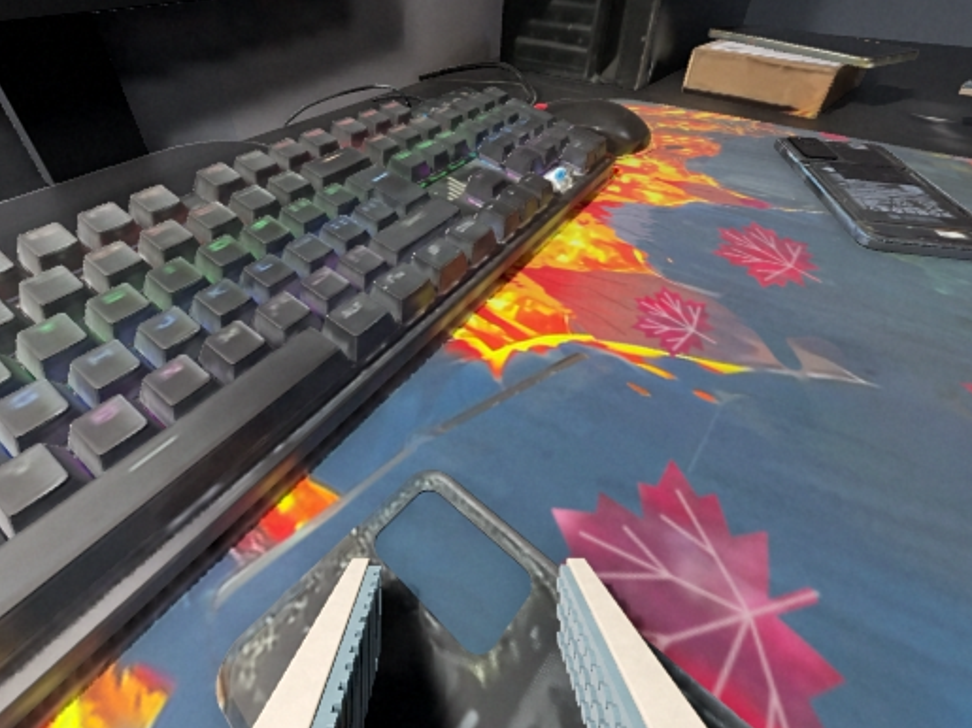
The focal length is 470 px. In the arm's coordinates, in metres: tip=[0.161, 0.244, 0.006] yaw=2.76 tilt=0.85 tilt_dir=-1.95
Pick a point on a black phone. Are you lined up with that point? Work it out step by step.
Black phone: at (925, 221)
Spot straight below the gripper: (467, 618)
Error right in the image ≈ 0.258 m
Error up in the image ≈ 0.190 m
Image right, in the arm's axes = (cos(yaw), sin(yaw)) = (cos(2.76), sin(2.76)) = (-0.928, 0.372)
Image up, in the arm's axes = (-sin(yaw), cos(yaw)) = (-0.372, -0.928)
Move = error right · image right + error up · image up = 0.258 · (-0.928, 0.372) + 0.190 · (-0.372, -0.928) = (-0.310, -0.080) m
Goal = tip + move = (0.161, 0.244) + (-0.310, -0.080) = (-0.149, 0.164) m
Distance to move = √((-0.310)² + (-0.080)²) = 0.320 m
Lined up (within 0.02 m)? 0.320 ≥ 0.02, so no
